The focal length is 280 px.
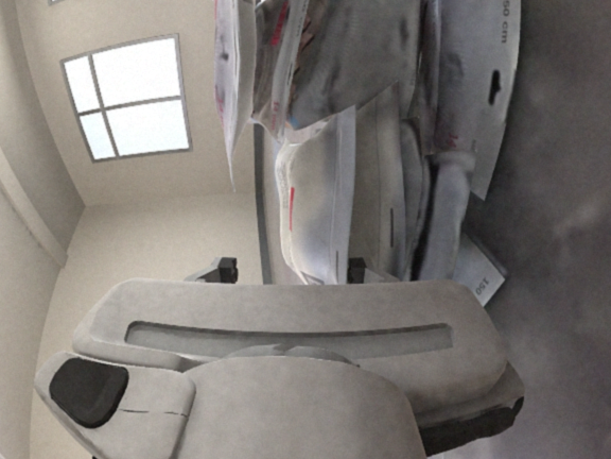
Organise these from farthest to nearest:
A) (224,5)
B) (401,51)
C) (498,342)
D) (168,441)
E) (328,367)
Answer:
(401,51), (224,5), (498,342), (328,367), (168,441)

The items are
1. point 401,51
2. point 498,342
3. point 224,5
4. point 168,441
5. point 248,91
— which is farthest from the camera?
point 248,91

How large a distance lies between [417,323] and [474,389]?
0.130 feet

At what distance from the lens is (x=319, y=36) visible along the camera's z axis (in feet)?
0.652

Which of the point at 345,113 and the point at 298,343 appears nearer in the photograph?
the point at 298,343

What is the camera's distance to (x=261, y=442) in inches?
1.69

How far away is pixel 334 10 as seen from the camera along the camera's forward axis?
0.182 meters

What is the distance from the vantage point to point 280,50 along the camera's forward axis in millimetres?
214

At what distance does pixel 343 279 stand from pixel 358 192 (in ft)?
0.223

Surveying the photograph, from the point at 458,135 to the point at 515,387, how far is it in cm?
19.8

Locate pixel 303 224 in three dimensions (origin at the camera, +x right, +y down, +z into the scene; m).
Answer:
(-0.001, -0.004, 0.227)

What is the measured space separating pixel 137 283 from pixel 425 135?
0.772 ft

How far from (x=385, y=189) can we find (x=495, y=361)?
126 millimetres

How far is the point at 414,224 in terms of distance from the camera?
17.7 centimetres

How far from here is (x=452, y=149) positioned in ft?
0.722

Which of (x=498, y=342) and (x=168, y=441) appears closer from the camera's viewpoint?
(x=168, y=441)

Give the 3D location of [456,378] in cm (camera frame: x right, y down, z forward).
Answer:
(5.5, 5.4, 8.2)

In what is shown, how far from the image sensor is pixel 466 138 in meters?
0.204

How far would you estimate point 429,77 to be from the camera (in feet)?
0.638

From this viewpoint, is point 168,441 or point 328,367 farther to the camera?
point 328,367

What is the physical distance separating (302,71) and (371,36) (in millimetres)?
67

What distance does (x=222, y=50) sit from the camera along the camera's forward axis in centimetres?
17.2

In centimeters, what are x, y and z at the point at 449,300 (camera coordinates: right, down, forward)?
(7.2, 3.6, 12.6)
